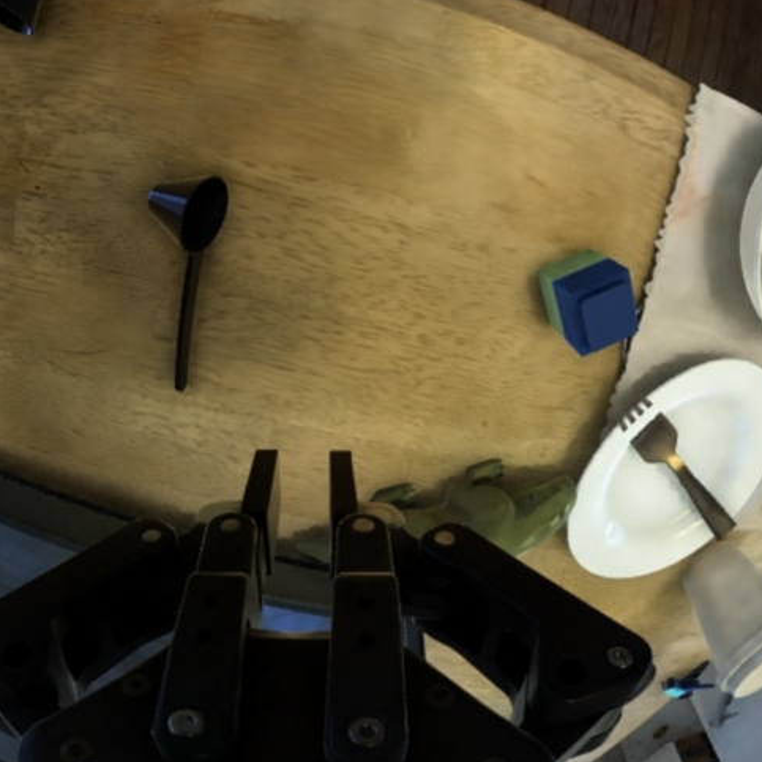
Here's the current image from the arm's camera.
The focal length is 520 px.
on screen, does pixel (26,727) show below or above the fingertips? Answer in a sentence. In the camera image, pixel (26,727) is below the fingertips.
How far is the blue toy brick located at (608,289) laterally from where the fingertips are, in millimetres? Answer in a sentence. For the fingers to line up with the blue toy brick located at (608,289), the hand should shift 126 mm to the right.
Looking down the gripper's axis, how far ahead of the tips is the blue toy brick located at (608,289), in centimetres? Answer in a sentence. Counting only the direction the gripper points, the blue toy brick located at (608,289) is ahead of the jaw tips by 5.4 cm.
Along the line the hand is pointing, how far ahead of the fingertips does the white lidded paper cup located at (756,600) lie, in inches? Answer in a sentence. The fingertips would draw level with the white lidded paper cup located at (756,600) after a forward move of 2.1 in.
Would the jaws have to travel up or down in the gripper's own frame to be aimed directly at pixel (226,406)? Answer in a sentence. For pointing at pixel (226,406), the required vertical shift in gripper coordinates is down.
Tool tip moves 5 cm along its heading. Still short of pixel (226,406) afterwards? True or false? true
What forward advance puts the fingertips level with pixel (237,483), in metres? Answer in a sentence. Depth-wise, along the approach, pixel (237,483) lies in front of the fingers by 0.114 m.
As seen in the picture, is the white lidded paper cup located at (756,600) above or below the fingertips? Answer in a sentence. The white lidded paper cup located at (756,600) appears below the fingertips in the picture.
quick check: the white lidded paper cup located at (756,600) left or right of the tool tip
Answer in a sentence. Compared with the jaws, the white lidded paper cup located at (756,600) is off to the right.
